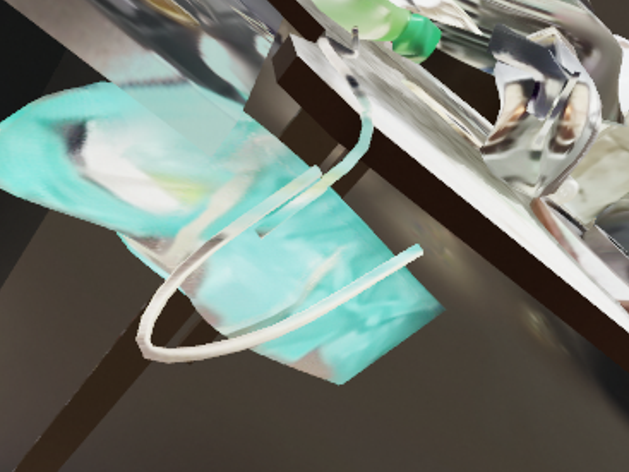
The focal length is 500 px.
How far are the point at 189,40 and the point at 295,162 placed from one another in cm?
7.9

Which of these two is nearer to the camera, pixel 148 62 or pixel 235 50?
pixel 148 62

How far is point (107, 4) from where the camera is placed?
0.197m

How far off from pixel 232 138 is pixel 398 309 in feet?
0.389

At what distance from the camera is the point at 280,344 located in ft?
0.786

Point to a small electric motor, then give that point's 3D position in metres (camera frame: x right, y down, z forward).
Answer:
(528, 160), at (0.126, -0.046, 0.296)

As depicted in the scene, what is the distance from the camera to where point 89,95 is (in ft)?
0.662

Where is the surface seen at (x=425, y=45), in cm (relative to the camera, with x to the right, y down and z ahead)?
(9.8, -16.9, 42.8)

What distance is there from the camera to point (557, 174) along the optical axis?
31.7 centimetres

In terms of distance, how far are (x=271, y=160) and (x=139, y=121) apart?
0.061 metres

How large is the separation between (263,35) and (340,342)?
224 mm

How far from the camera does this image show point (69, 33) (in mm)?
190

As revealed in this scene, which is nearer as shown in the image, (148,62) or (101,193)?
(148,62)

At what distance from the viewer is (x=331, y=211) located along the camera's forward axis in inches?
9.52

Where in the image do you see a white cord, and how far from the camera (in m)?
[242, 222], 0.212 m

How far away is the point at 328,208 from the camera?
0.791 feet

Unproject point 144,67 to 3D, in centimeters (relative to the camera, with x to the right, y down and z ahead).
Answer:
(-6.8, -6.8, 19.3)

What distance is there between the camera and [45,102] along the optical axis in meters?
0.195
